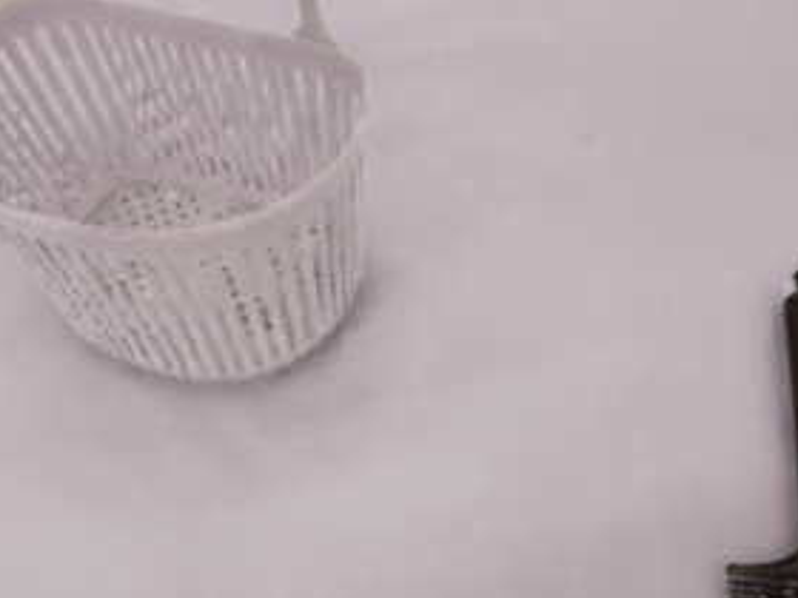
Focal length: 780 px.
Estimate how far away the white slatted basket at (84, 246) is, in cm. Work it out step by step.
True size ≈ 12.1 cm
Edges: (14, 255), (316, 2)
Size in the image = √((316 − 14)² + (255 − 2)²) = 394 px
Depth = focal length × true size / size in the image = 780 × 12.1 / 394 = 24.0 cm
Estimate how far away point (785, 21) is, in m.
0.366
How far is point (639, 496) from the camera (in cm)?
27.2
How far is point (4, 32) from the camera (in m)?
0.266
